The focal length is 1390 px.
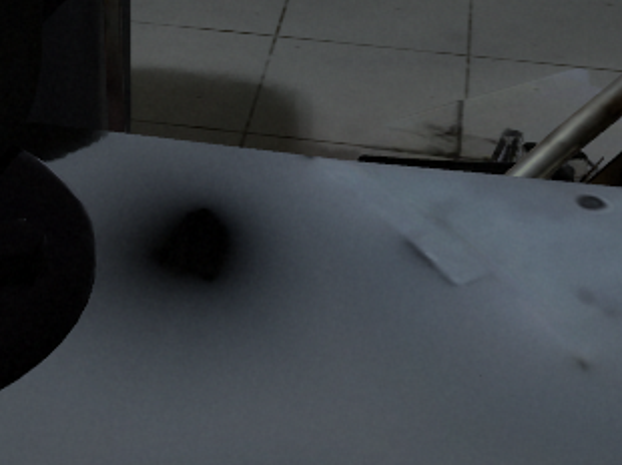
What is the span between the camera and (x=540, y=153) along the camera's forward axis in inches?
62.00

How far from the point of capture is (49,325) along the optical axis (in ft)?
1.236

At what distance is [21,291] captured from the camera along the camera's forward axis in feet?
1.245

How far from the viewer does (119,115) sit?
0.584 meters

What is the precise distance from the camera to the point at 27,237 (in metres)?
0.380

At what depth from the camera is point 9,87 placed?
0.420 m

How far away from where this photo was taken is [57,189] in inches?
16.65

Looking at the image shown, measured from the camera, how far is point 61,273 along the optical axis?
0.388 meters
